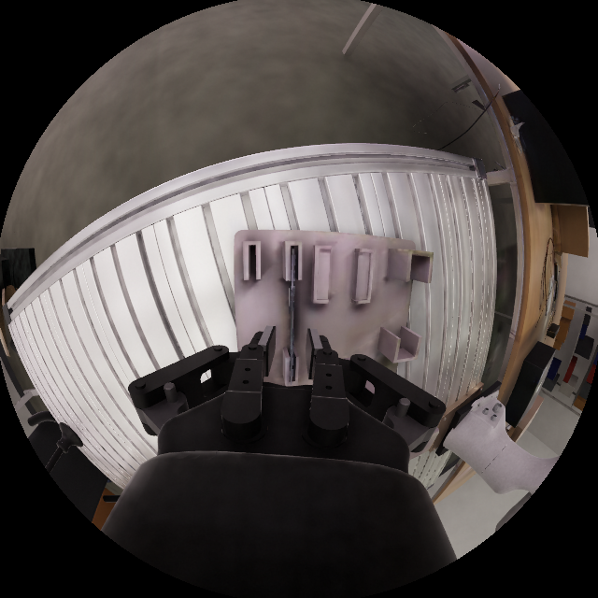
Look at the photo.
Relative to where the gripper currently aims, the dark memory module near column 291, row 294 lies 0 mm to the right and 28 mm up.
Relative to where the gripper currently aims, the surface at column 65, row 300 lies 314 mm to the left and 27 mm up.
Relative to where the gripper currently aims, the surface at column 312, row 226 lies 20 mm to the right and 91 mm up.
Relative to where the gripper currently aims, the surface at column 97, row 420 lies 349 mm to the left and 189 mm down.
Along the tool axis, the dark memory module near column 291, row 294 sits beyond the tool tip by 36 mm.
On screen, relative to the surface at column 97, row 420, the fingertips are higher.
